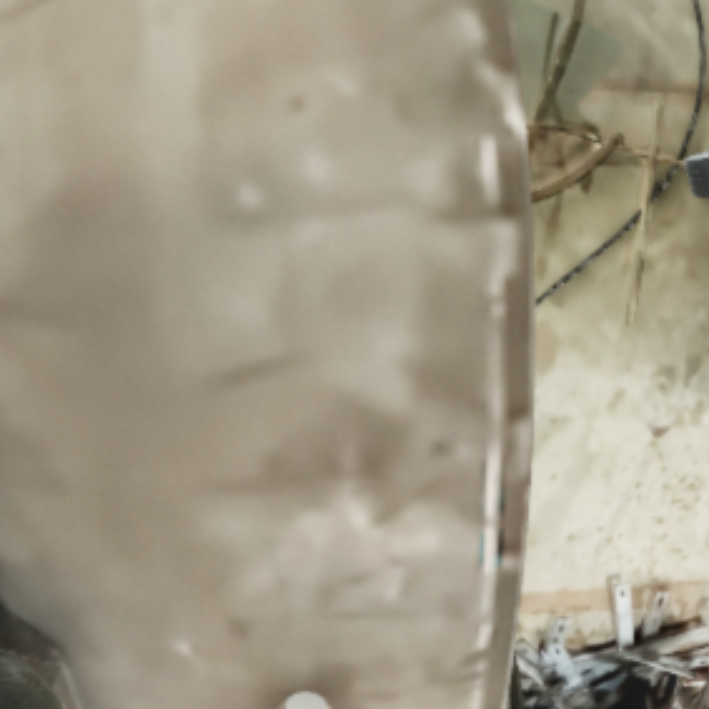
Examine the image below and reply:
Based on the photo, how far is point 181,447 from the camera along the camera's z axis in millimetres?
117

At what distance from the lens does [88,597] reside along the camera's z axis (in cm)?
13.0

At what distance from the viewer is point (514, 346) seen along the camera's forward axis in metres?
0.10

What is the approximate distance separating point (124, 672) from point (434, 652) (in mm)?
73

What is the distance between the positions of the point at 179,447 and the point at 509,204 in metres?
0.07

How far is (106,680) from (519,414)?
0.372 ft

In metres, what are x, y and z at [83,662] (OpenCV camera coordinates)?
(-0.063, 0.075, 0.136)

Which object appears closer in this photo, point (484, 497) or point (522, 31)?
point (484, 497)

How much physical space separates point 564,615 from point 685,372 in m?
0.41

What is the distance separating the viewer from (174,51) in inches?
3.88

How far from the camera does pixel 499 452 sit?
0.11 m

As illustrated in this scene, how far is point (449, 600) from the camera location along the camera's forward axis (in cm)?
11.9

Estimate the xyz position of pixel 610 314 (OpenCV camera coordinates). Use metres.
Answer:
(0.334, -0.053, 0.812)

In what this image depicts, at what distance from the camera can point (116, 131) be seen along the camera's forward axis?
4.05 inches

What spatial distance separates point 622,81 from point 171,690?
0.83 metres

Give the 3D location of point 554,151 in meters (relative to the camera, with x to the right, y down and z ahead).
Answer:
(0.255, -0.250, 0.770)

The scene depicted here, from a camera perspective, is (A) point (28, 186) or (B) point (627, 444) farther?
(B) point (627, 444)

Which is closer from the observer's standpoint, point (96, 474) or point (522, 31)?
point (96, 474)

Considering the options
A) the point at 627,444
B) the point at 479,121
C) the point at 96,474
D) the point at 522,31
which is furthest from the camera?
the point at 627,444

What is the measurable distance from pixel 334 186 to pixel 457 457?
49 mm

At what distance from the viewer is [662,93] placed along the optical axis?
733 millimetres

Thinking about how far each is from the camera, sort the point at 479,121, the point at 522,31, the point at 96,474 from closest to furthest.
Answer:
the point at 479,121 → the point at 96,474 → the point at 522,31

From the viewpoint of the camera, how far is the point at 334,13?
0.10 meters
